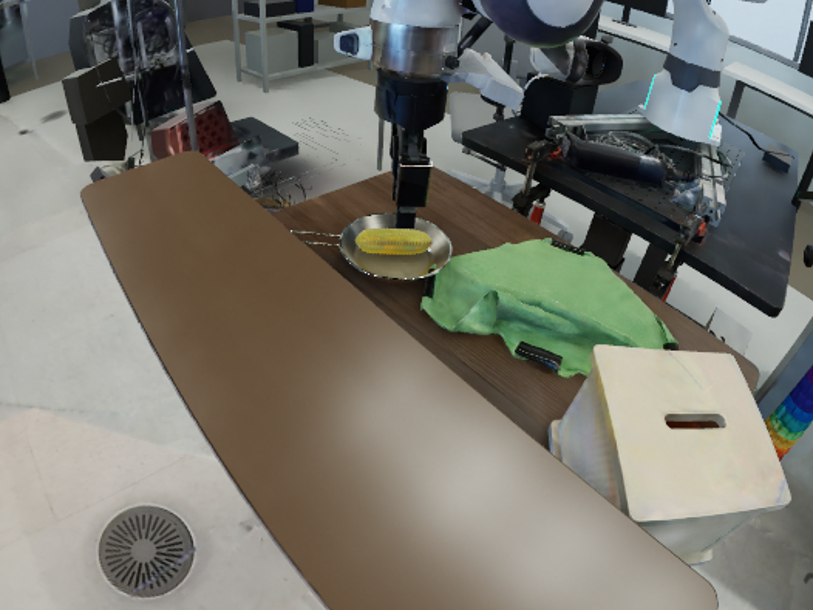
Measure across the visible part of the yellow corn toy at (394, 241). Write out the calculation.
Physical span ~ 9.4 cm
Endpoints: (355, 241), (432, 241)
Span in the image = 432 - 355 = 77 px
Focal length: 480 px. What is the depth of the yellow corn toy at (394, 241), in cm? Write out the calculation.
Depth = focal length * physical span / span in the image = 480 * 9.4 / 77 = 58.6 cm
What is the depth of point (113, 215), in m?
0.43
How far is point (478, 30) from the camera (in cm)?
82.1
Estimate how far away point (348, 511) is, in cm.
21.8
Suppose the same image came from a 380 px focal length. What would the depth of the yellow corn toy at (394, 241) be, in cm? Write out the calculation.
Depth = focal length * physical span / span in the image = 380 * 9.4 / 77 = 46.4 cm
